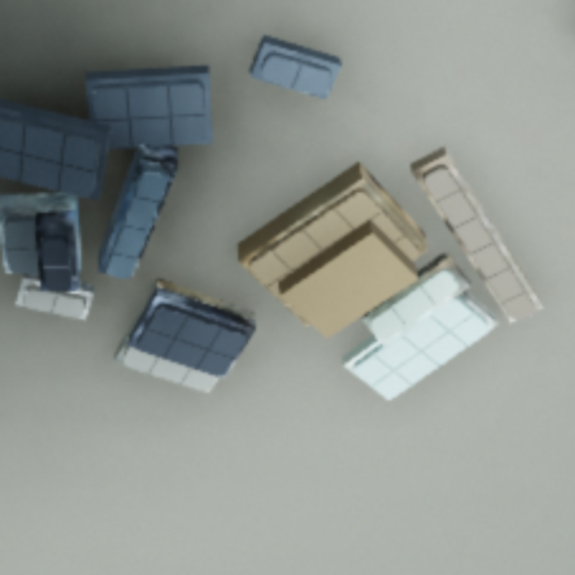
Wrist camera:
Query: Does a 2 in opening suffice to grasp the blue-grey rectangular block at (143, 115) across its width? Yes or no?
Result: Yes.
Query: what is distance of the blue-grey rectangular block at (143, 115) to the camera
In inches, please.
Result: 10.4
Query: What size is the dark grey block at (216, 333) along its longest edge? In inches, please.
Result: 1.0
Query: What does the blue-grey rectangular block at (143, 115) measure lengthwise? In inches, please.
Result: 0.9
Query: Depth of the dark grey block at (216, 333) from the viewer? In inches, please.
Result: 11.7
